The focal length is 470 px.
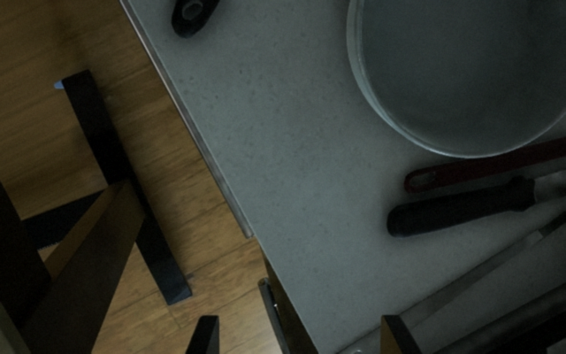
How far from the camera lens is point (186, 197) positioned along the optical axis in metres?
1.290

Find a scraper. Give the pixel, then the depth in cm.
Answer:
(544, 151), 40.4 cm

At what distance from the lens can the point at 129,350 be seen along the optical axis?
4.471 ft

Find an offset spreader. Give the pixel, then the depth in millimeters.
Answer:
(553, 186), 413 millimeters

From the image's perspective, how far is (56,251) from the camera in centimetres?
69.2

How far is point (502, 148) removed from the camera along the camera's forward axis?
1.100 ft

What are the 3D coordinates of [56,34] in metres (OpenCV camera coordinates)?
(-0.553, -0.348, 1.154)

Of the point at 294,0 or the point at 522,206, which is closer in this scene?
the point at 294,0

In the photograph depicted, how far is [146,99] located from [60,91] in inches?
8.18

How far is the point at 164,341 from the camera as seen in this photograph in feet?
4.504

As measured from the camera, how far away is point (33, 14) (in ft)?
3.730

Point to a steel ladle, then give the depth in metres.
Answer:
[411,321], 0.429 metres

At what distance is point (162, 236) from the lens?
1.180 m

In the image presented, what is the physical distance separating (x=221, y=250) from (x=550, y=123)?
1095 millimetres

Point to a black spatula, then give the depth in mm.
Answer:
(177, 16), 326 mm

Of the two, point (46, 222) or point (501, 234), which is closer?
point (501, 234)

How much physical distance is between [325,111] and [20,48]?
41.52 inches

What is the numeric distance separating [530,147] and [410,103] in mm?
114

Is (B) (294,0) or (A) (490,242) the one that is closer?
(B) (294,0)

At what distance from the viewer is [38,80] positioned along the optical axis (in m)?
1.171

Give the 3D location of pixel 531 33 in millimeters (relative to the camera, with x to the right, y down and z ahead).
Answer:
(197, -114, 375)
